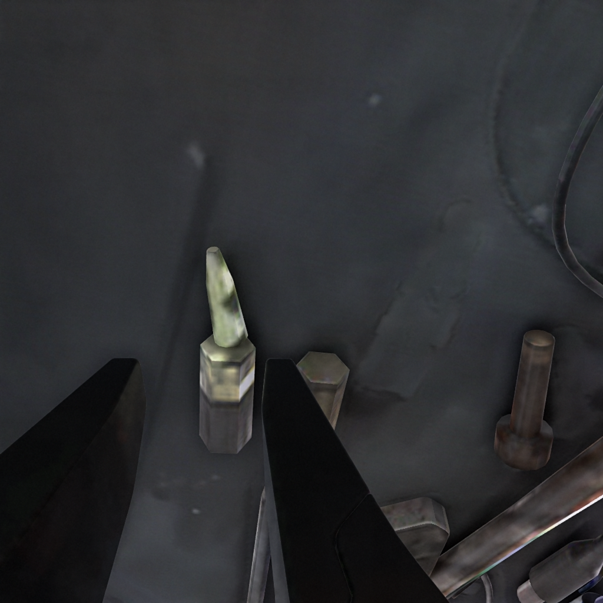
Would the bolt remain out ahead of the end effector after it moves 21 millimetres forward? Return a boolean.
Answer:
false
how far left-right is the bolt relative to the hand
Tell me briefly.
Answer:
58 millimetres right, approximately.
can u tell if the dark grey tapered cylinder is left or right of gripper
Answer in a sentence.
Answer:
Pretty sure it's right.
So is the surface at x=589, y=583 left of the fingers, or right of them? Tell me briefly.
Answer:
Should be right.
Compute the lateral displacement of the surface at x=95, y=56 from the center of the fingertips. Tell me briefly.
Answer:
Probably 14 millimetres left.
Hey, is the hand aimed at the surface at x=251, y=528 to within about 30 millimetres? Return a boolean.
Answer:
false
Given the gripper's current pointing direction, how far ahead of the fingertips is the dark grey tapered cylinder? Tell me briefly.
Answer:
About 11 millimetres, forward only.
